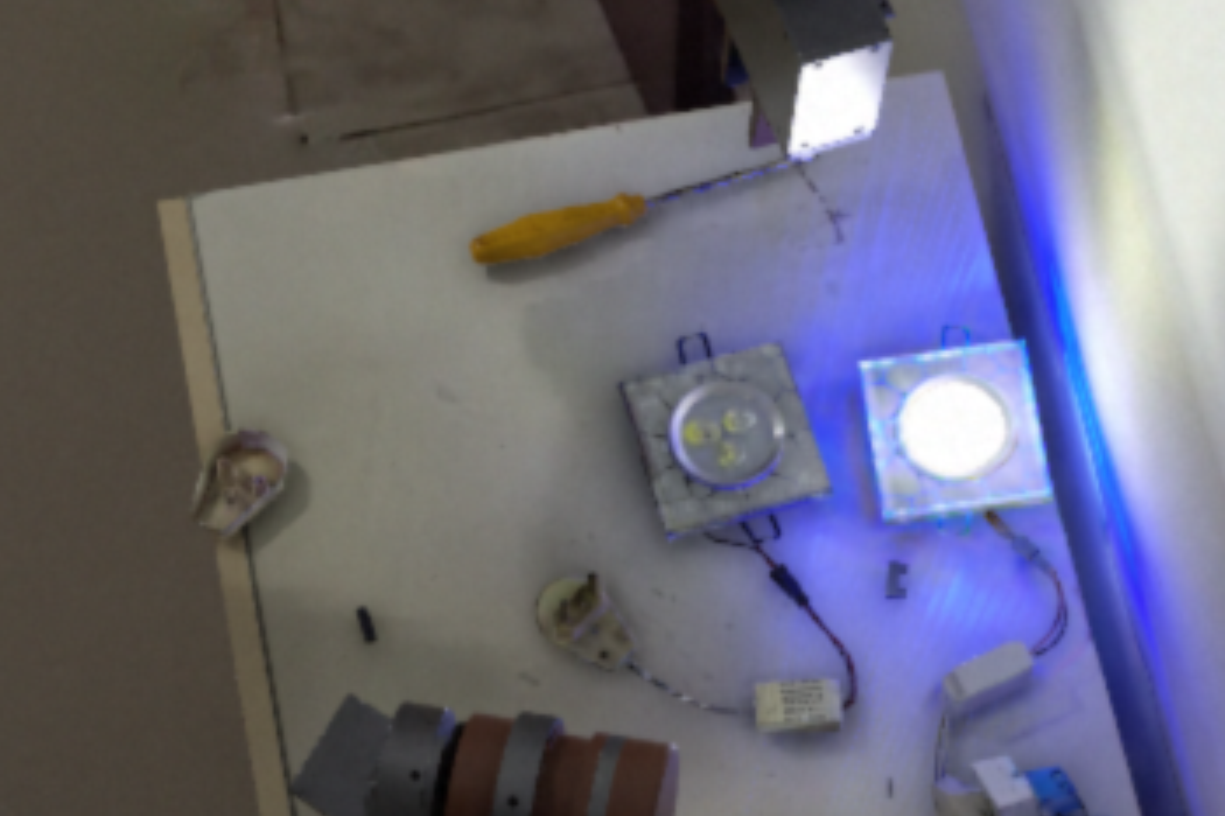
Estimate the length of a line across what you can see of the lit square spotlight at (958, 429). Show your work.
Real size ~ 8.1 cm
Endpoints: (872, 445), (1039, 415)
Size in pixels = sqrt((1039 - 872)**2 + (445 - 415)**2) = 170 px
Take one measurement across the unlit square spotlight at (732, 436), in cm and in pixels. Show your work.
Real size ~ 8.1 cm
Endpoints: (644, 465), (804, 413)
Size in pixels = sqrt((804 - 644)**2 + (465 - 413)**2) = 168 px
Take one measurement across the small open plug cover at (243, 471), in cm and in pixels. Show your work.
Real size ~ 5.5 cm
Endpoints: (194, 521), (276, 439)
Size in pixels = sqrt((276 - 194)**2 + (521 - 439)**2) = 116 px
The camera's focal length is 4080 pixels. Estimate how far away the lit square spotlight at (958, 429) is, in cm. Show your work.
Depth = focal length * real size / size in pixels = 4080 * 8.1 / 170 = 194.4 cm
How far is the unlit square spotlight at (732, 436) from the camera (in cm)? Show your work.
Depth = focal length * real size / size in pixels = 4080 * 8.1 / 168 = 196.7 cm
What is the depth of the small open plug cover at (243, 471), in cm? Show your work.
Depth = focal length * real size / size in pixels = 4080 * 5.5 / 116 = 193.4 cm
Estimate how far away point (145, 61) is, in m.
2.89
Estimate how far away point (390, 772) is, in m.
1.39
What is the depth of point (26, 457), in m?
2.75
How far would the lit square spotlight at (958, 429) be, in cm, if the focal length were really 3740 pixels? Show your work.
Depth = focal length * real size / size in pixels = 3740 * 8.1 / 170 = 178.2 cm
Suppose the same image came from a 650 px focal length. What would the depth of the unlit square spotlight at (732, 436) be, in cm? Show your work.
Depth = focal length * real size / size in pixels = 650 * 8.1 / 168 = 31.3 cm
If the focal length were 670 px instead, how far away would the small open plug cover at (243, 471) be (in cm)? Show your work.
Depth = focal length * real size / size in pixels = 670 * 5.5 / 116 = 31.8 cm
